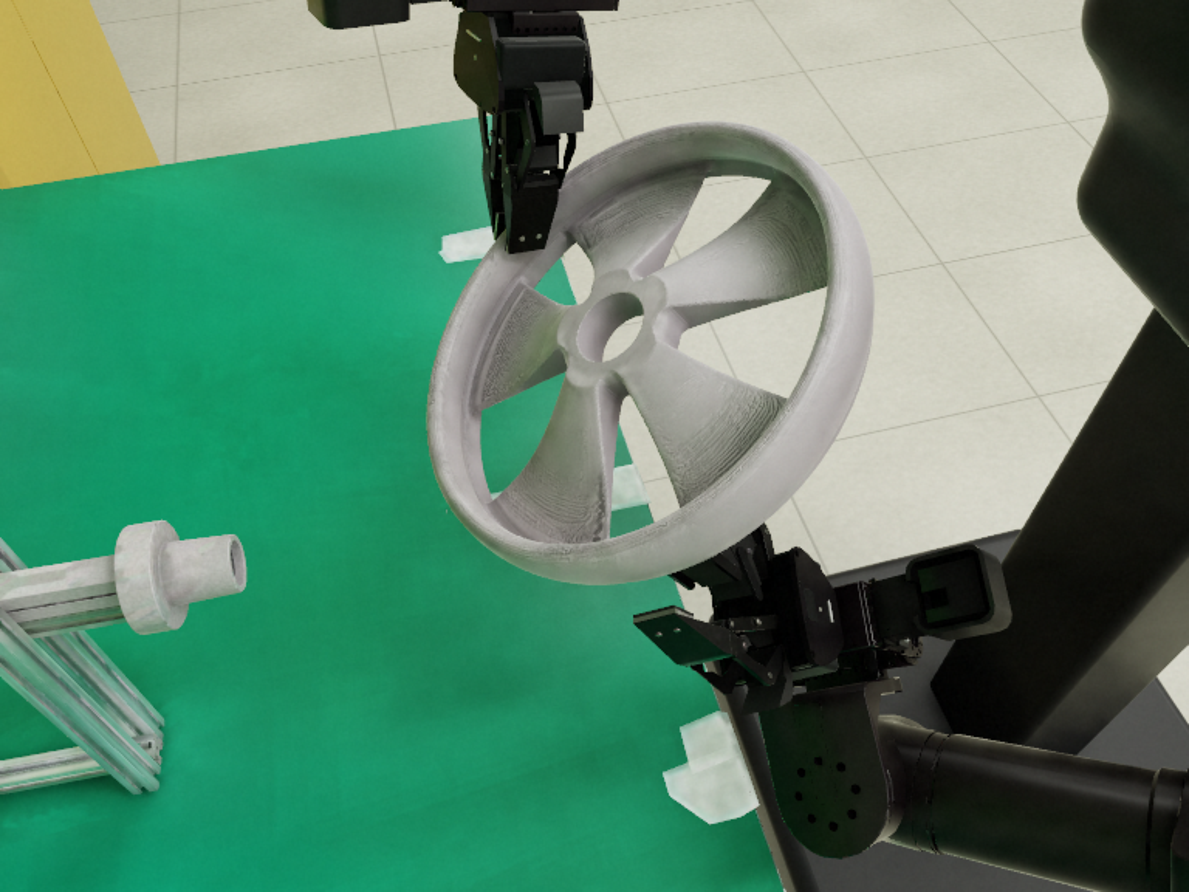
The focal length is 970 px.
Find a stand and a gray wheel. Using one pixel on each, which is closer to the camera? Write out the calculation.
Stand: at (36, 612), depth ≈ 58.7 cm
Gray wheel: at (706, 460), depth ≈ 52.0 cm
Comparison: 52.0 < 58.7
Answer: gray wheel
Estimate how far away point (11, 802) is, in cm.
76.0
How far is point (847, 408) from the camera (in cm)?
48.9
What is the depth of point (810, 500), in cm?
192.1
